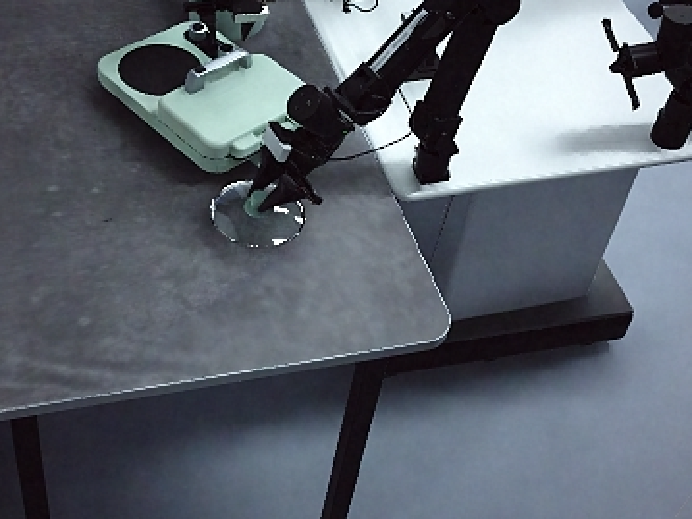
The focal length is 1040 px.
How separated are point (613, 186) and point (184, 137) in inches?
38.88

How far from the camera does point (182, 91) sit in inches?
71.59

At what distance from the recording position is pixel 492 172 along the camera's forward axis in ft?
6.25

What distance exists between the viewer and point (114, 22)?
2.08 meters

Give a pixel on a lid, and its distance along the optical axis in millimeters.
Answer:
[272,230], 1691 millimeters

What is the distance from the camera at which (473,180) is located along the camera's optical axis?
1886mm

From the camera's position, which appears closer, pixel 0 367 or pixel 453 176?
pixel 0 367

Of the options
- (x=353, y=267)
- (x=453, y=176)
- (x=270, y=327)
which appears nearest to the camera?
(x=270, y=327)

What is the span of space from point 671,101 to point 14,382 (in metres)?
1.26

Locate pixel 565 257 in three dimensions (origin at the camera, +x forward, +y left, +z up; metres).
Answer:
(2.400, -0.505, 0.005)

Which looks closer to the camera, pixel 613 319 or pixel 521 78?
pixel 521 78

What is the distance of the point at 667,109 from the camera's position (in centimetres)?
195.5

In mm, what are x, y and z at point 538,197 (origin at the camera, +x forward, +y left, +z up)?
(2207, -408, 131)

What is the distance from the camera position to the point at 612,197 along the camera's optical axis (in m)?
2.29

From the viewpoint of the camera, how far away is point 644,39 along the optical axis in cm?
224.5

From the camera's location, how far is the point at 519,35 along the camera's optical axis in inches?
87.06

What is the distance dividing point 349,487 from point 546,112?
831mm

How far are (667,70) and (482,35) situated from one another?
40.3cm
